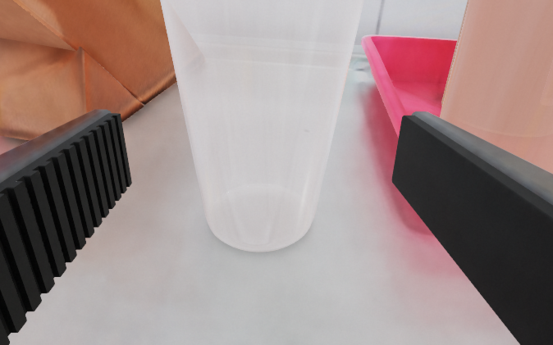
Q1. Which of the clear plastic cup seen at (241, 105) and the spot at (139, 24) is at the front, depth-wise? Tell me briefly.
A1. The clear plastic cup seen at (241, 105) is closest.

Q2. what depth is the spot at (408, 292) at
Round it. Tell me briefly.
A2. Somewhere near 15 centimeters.

Q3. Assess if the spot at (92, 332) is at a larger distance from the camera than the spot at (470, 151). True or false?
A3. true

Q4. In the actual world, the spot at (470, 151) is how far from the clear plastic cup seen at (241, 105)? Round it. Tell me briefly.
A4. Straight line: 7 centimeters.

Q5. how far away is the spot at (436, 191) from the camera in this shot
Round it. Tell me briefly.
A5. The camera is 8 centimeters from the spot at (436, 191).

Q6. Give me the range from the camera to the spot at (221, 268). Round it. Tell me briefly.
A6. Close to 16 centimeters.

